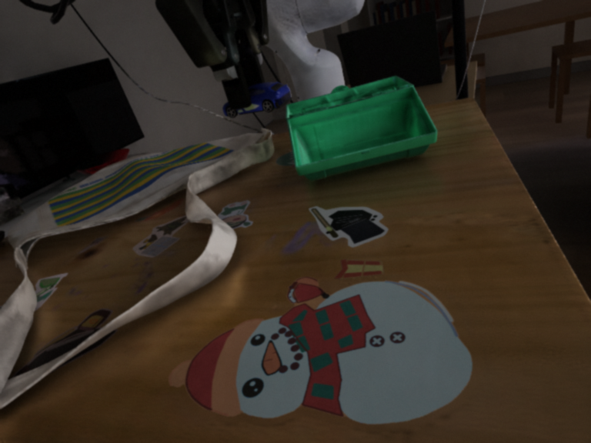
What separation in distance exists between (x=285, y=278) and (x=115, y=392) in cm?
12.0

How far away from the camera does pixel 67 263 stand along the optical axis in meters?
0.38

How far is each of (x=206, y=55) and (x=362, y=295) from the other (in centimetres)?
22.6

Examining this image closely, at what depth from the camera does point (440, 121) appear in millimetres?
457

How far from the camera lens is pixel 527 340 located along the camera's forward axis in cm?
17.3

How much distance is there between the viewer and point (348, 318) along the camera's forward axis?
0.702ft

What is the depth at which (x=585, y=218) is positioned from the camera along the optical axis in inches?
67.76

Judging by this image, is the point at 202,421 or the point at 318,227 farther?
the point at 318,227

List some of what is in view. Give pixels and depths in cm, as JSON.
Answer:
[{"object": "blue toy car", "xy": [262, 98], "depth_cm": 34.5}, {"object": "green storage box", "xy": [341, 131], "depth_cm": 41.8}, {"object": "black rectangular panel", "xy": [386, 51], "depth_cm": 144.9}, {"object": "printed tote bag", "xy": [97, 205], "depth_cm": 50.9}]

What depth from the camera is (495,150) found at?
1.154 ft

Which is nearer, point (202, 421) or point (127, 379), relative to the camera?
point (202, 421)

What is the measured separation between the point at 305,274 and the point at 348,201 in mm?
102

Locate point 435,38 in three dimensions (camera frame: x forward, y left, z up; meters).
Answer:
(1.362, -0.506, 0.658)

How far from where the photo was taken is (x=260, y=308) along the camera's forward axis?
0.24m

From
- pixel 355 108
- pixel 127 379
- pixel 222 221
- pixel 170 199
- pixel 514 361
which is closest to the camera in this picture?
pixel 514 361

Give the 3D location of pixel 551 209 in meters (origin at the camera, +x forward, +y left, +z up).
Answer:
(1.841, -1.247, 0.058)

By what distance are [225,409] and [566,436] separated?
14.0 cm

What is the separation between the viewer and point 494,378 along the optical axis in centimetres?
16.2
